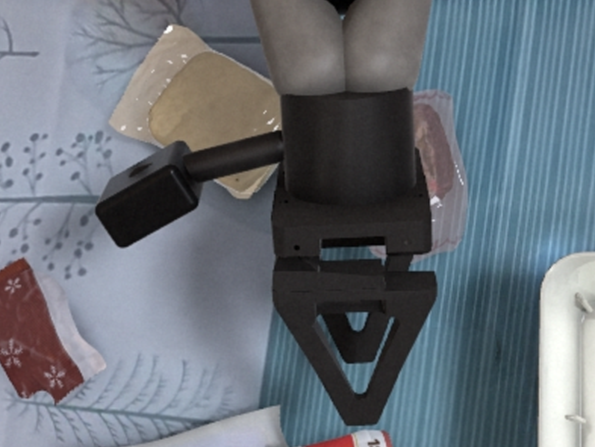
> What depth would a depth sensor at the camera report for the spot at <480, 188>? Roughly is fine. Answer in a sentence.
The spot at <480, 188> sits 69 cm from the camera.
> I want to know how far the reddish-brown snowflake packet near <15, 317> is from the camera. Roughly is fine. Answer in a sentence.
In this image, the depth of the reddish-brown snowflake packet near <15, 317> is roughly 75 cm.
> Kindly provide the distance between the spot at <506, 185> and the reddish-brown snowflake packet near <15, 317>. Roughly is fine. Answer in a sentence.
The direct distance between the spot at <506, 185> and the reddish-brown snowflake packet near <15, 317> works out to 28 cm.
> Looking at this photo, what's the depth of the spot at <506, 185>? Roughly is fine. Answer in a sentence.
The distance from the camera to the spot at <506, 185> is 69 cm.
> What distance is the spot at <510, 394> from the camera at? Roughly is fine. Answer in a sentence.
Looking through the camera, the spot at <510, 394> is about 67 cm away.
> How far from the camera would you say the spot at <483, 112> is? Roughly is fine. Answer in a sentence.
The estimated depth of the spot at <483, 112> from the camera is 70 cm.
